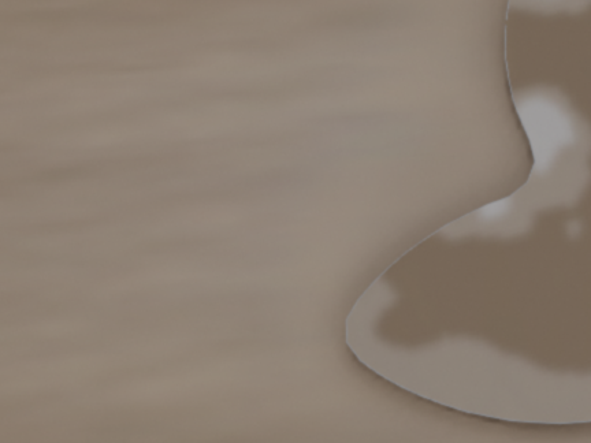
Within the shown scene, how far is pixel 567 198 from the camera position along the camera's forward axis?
0.302 meters

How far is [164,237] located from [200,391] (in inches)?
0.85

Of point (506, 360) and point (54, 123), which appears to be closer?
point (506, 360)

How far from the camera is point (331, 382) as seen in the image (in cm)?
30.1

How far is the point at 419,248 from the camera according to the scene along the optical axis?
303 millimetres

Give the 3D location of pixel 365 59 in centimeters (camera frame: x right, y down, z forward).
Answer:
(0.9, -2.2, 31.5)

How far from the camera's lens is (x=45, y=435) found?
30.4 centimetres

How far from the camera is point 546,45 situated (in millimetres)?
309

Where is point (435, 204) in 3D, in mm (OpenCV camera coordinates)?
(18, -2, 307)

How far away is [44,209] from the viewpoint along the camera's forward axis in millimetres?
314

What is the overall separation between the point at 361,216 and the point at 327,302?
0.012 metres

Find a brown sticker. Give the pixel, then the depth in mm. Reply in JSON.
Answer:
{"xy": [536, 319], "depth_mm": 298}

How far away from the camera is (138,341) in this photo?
307 mm

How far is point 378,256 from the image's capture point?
0.306 meters

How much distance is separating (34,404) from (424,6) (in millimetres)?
74

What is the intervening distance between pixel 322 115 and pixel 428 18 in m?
0.020
